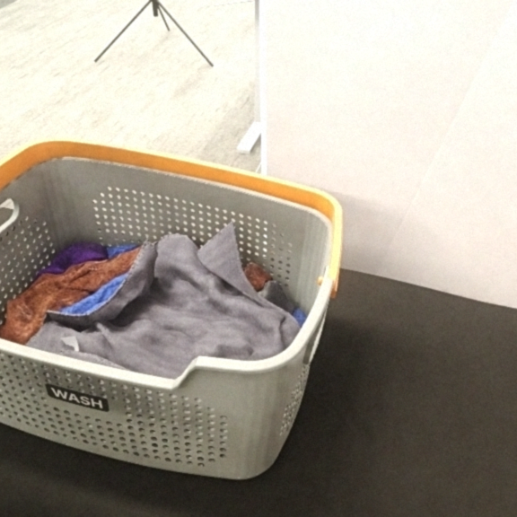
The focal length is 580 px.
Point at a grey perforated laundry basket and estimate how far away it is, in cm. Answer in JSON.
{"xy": [74, 183], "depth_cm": 68.7}
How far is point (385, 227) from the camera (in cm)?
78.5
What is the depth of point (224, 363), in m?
0.433
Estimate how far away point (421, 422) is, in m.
0.631
